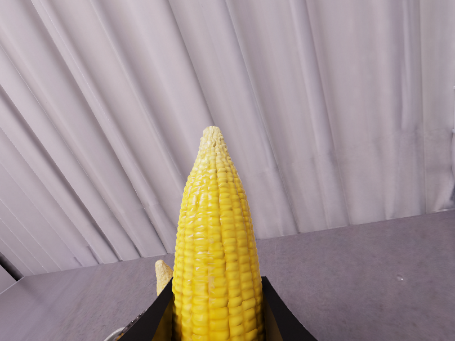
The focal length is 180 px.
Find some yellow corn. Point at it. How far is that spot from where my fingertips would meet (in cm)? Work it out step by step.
Where the fingertips would meet: at (219, 288), depth ≈ 12.3 cm
Yellow corn: at (209, 304), depth ≈ 8.9 cm
Forward = object depth − fingertip depth = 8.9 − 12.3 = -3.4 cm
Right of the fingertips ≈ -0.4 cm
Down from the fingertips ≈ -1.2 cm
Total distance = √(forward² + right² + down²) = √((-3.4)² + (-0.4)² + (-1.2)²) = 3.6 cm
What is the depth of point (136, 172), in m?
0.58
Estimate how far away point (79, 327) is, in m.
0.51
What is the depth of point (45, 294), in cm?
75.1
